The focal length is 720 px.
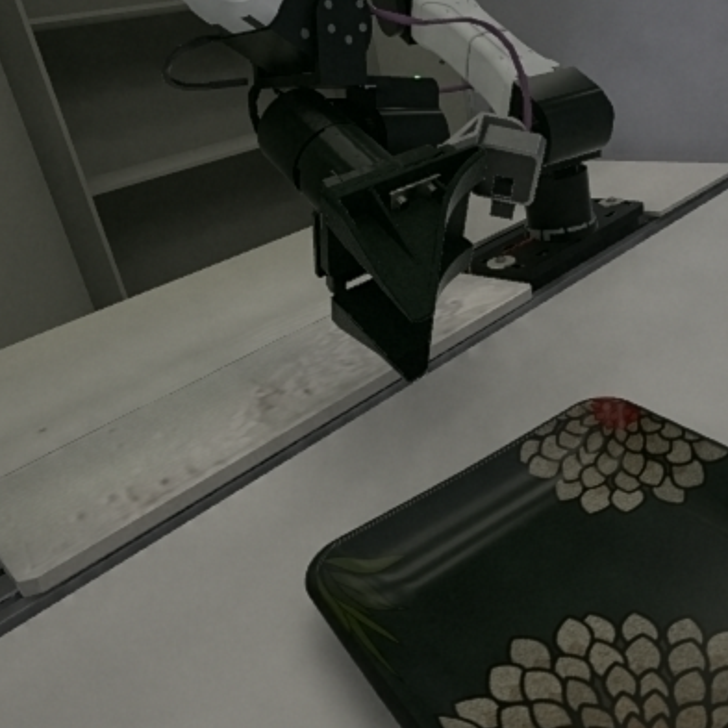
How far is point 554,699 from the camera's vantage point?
0.865ft

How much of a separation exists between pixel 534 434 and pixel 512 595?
0.092 m

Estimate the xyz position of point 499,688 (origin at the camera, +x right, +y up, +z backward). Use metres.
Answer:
(0.050, -0.118, -0.274)

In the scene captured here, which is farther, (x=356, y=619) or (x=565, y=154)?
(x=565, y=154)

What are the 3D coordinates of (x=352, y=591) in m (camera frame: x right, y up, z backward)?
(-0.003, -0.096, -0.322)

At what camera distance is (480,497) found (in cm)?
35.7

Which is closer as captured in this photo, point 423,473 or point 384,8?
point 423,473

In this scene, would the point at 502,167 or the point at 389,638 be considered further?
the point at 502,167

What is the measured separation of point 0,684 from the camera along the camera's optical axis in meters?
0.356

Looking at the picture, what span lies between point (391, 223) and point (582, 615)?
203 mm

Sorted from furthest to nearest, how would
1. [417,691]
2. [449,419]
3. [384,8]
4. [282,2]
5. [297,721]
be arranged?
[384,8], [449,419], [282,2], [297,721], [417,691]

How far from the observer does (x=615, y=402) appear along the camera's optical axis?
1.245 feet

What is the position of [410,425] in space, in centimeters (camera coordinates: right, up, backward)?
(3.1, -3.8, -46.8)

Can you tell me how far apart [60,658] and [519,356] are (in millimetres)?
322

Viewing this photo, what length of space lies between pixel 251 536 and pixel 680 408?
253mm

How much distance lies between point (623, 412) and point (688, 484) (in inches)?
2.13

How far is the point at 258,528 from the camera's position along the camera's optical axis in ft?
1.346

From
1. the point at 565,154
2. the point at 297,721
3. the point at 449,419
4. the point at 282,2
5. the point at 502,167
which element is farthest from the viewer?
the point at 565,154

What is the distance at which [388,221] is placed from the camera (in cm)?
37.1

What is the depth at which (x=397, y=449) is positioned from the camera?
44.7cm

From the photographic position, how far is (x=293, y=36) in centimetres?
41.2

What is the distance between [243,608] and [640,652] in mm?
180

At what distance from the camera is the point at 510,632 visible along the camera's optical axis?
0.294 meters
